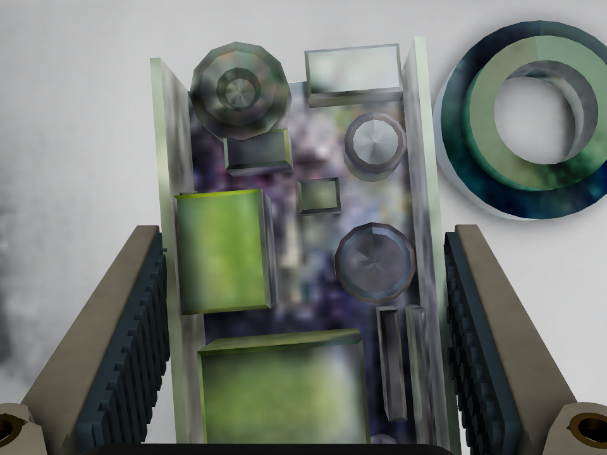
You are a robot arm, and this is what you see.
Operator: What distance is the point at (311, 32) from the camera at?
a) 0.383 m
b) 0.269 m
Robot: b
Operator: Give the depth of the point at (561, 218) relative to the camera.
a) 0.185 m
b) 0.267 m
Robot: b
Operator: Estimate the camera's range to the point at (181, 391).
a) 0.138 m
b) 0.063 m
c) 0.029 m
d) 0.013 m
Robot: a
Operator: Could you estimate how far the point at (404, 245) is from the camera?
a) 0.501 m
b) 0.141 m
c) 0.266 m
Robot: b
Operator: Could you estimate how far the point at (415, 158) is from the camera?
a) 0.071 m
b) 0.152 m
Robot: b
Operator: Between the point at (43, 28) and the point at (501, 304), which is nearer the lens?
a) the point at (501, 304)
b) the point at (43, 28)
Robot: a
Operator: Estimate the true distance between the point at (501, 304) and the point at (404, 245).
a) 0.055 m
b) 0.080 m
c) 0.026 m
d) 0.038 m
Robot: c
